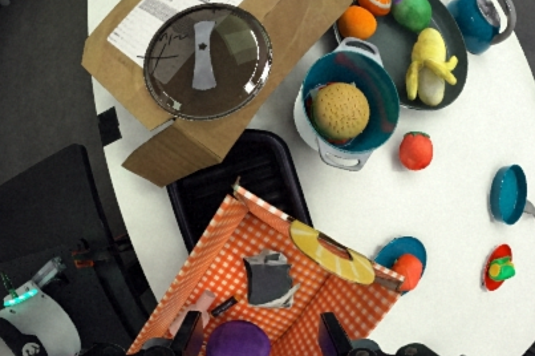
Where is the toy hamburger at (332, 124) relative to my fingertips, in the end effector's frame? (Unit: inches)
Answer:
Move the gripper 3.1 inches to the right, 5.5 inches up and 5.6 inches forward.
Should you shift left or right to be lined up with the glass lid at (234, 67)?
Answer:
Left, judging by the image.
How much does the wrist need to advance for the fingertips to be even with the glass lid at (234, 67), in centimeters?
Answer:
Around 5.9 centimeters forward.
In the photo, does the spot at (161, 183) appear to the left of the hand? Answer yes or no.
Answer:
yes
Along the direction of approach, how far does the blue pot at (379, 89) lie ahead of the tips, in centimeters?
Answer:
Looks like 15.0 centimeters.
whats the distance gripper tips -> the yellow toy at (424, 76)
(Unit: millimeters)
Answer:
348 millimeters from the fingertips.
